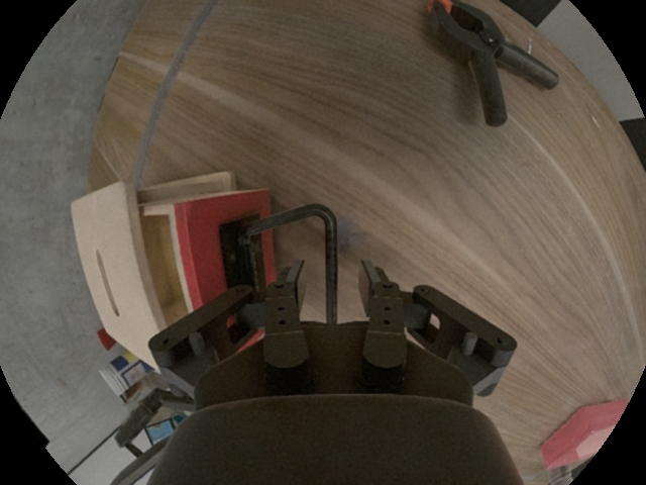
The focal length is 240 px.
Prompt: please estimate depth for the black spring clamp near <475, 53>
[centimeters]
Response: Depth: 9.7 centimeters.

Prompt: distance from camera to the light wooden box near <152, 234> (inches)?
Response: It's roughly 7.4 inches from the lens.

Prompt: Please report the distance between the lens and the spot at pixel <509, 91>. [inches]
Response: Its depth is about 4.5 inches.

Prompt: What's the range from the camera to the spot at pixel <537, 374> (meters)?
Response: Maybe 0.159 meters.

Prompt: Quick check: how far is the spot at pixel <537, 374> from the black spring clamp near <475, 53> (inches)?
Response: approx 12.3 inches

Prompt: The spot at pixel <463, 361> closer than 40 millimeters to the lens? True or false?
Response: false

